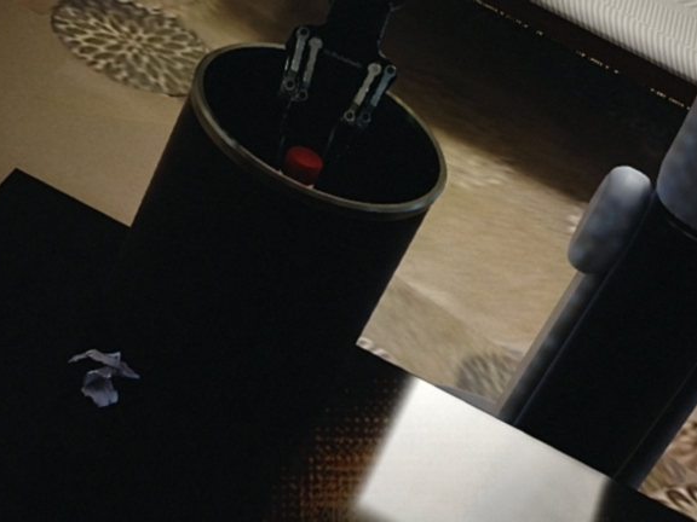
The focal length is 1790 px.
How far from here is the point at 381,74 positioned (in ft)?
4.791

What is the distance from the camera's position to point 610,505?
163.8 cm

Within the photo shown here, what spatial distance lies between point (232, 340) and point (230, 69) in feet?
0.767

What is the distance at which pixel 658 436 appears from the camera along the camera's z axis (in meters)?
2.282

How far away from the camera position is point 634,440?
227.3 centimetres

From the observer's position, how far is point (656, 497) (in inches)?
123.38

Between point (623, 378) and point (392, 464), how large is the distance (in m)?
0.732

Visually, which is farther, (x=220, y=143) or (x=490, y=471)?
(x=490, y=471)

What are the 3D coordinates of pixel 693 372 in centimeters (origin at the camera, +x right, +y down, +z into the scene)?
(43.6, 14.1, 225.1)

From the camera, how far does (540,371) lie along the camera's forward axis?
7.492ft

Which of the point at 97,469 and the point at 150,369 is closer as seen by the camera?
the point at 97,469

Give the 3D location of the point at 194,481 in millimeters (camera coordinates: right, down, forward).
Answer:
(-123, 177, 1435)

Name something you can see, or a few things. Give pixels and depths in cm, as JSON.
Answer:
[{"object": "crumpled wrapper", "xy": [96, 387], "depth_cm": 146.7}, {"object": "black trash bin", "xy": [271, 279], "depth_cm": 142.9}]

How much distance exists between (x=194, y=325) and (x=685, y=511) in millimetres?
1858

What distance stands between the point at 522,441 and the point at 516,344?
66.10 inches

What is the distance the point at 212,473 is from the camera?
4.763 ft

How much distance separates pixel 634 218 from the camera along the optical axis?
2.153 meters

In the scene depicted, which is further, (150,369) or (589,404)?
(589,404)
